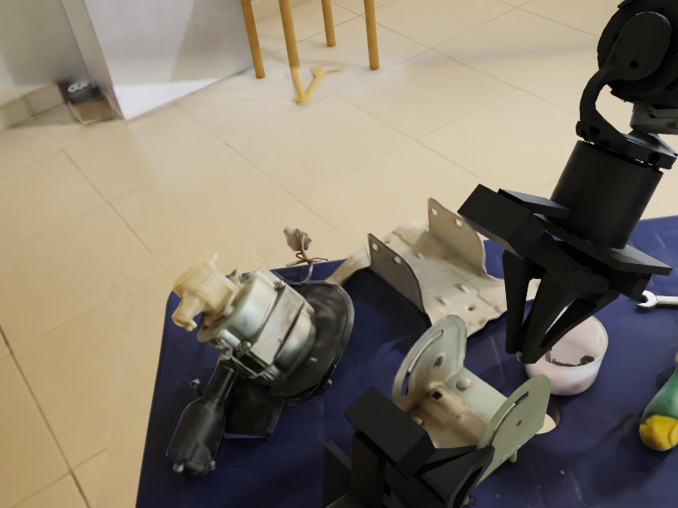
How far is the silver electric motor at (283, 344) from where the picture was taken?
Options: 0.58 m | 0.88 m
0.58 m

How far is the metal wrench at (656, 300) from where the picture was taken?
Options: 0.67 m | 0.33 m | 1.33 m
0.67 m

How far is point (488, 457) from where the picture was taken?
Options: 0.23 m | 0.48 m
0.48 m

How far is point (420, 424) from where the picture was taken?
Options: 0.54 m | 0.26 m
0.54 m

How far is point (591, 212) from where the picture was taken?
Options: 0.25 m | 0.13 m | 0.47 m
0.47 m

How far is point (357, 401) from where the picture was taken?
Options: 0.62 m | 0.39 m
0.39 m

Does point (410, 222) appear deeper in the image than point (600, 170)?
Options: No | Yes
Yes

